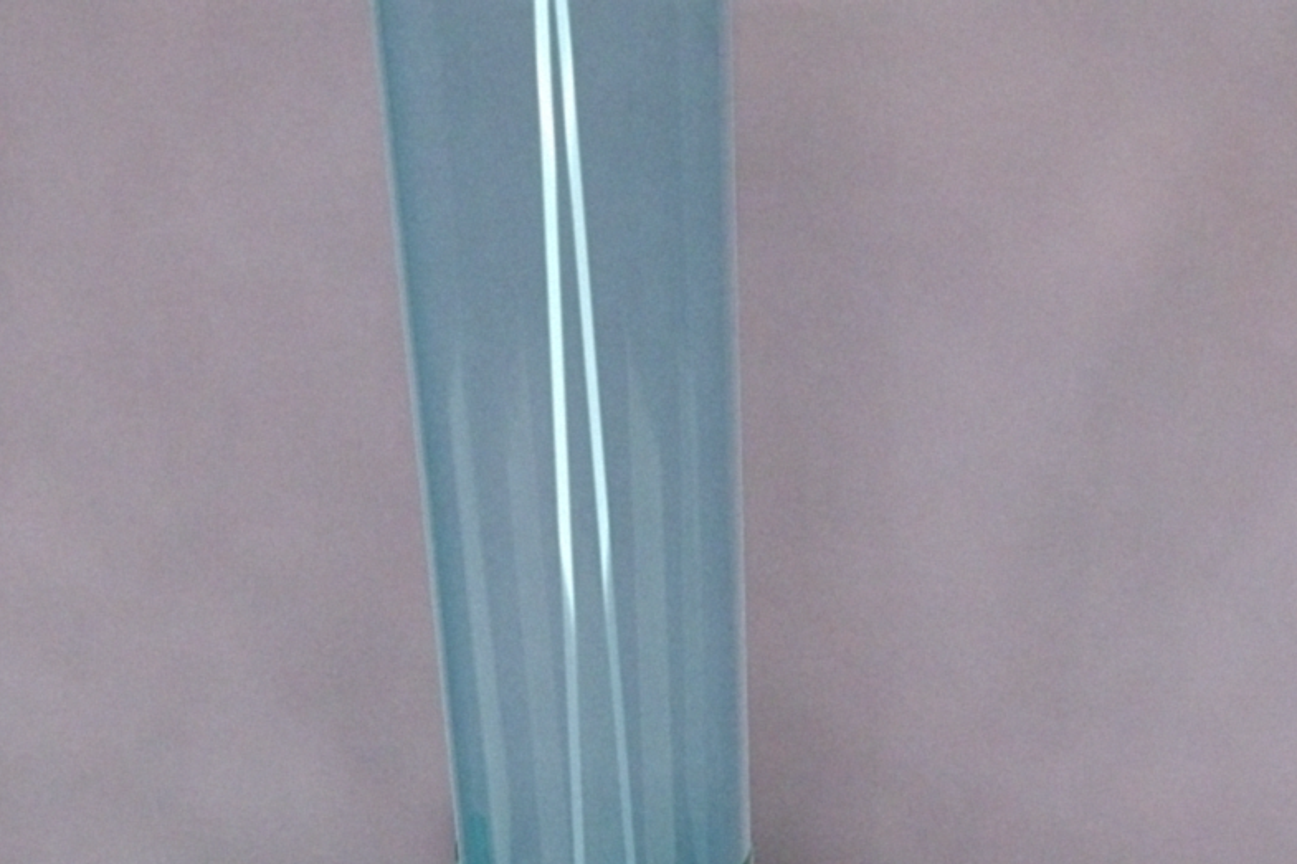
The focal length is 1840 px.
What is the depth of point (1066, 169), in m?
0.156
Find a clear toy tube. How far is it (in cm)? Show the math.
Location: (628, 683)
Edge pixels: (436, 637), (744, 629)
Size in the image = sqrt((744 - 436)**2 + (637 - 629)**2) = 308 px
True size ~ 2.6 cm
Distance from the camera = focal length * true size / size in the image = 1840 * 2.6 / 308 = 15.5 cm
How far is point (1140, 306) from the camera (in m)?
0.159
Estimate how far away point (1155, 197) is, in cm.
15.5
